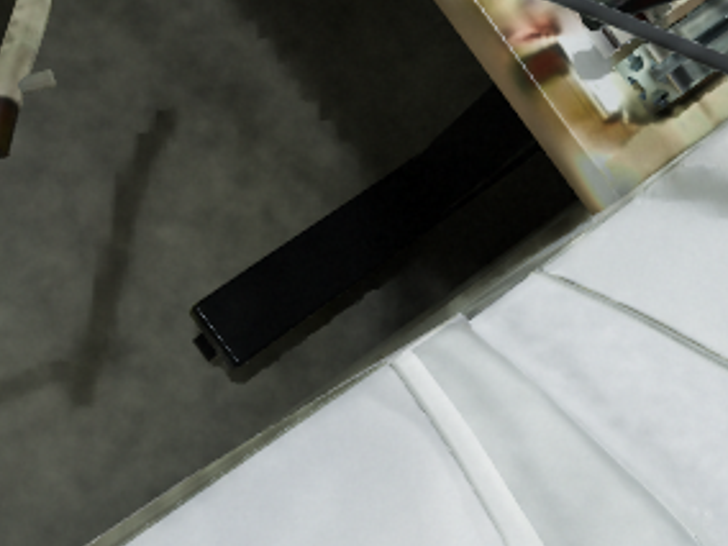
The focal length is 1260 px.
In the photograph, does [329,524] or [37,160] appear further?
[37,160]

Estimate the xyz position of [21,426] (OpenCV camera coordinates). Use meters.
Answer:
(-0.363, 0.164, 1.429)

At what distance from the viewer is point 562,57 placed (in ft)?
2.586

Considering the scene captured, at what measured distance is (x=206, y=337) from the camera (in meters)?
1.424

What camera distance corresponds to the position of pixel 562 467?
60.8cm

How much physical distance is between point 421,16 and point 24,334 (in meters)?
0.665

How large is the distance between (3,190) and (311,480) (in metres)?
0.978

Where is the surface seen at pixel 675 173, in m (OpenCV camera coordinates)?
(0.186, -0.060, 0.741)

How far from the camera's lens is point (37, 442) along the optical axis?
143.0 centimetres

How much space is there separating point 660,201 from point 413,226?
2.602ft

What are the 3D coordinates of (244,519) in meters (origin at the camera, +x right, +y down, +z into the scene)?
(-0.053, 0.112, 0.594)

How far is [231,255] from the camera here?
1550 mm

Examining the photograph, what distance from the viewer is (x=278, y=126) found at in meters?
1.611

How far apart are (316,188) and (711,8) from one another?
0.868 metres

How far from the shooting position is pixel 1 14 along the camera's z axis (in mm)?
1540

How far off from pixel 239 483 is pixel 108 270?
927mm

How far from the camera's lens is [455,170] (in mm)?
1409

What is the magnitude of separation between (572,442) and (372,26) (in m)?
1.153

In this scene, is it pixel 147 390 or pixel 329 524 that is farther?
pixel 147 390

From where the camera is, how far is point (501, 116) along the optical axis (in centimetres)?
127.8
